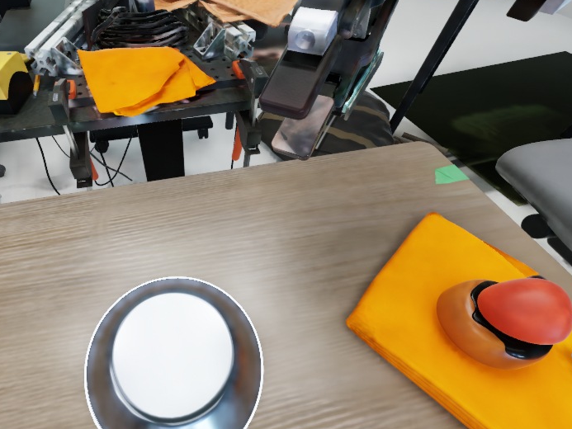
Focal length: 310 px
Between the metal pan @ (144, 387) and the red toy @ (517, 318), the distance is twenty-four centimetres.
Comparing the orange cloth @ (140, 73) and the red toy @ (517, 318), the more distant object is the orange cloth.
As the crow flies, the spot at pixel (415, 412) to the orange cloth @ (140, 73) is forty-eight centimetres.
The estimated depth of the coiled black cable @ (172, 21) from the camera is fifty centimetres.
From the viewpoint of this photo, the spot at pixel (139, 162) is one hundred twenty-six centimetres away.
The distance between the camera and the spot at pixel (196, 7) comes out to fifty-two centimetres.
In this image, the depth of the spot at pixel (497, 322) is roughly twenty-five centimetres.
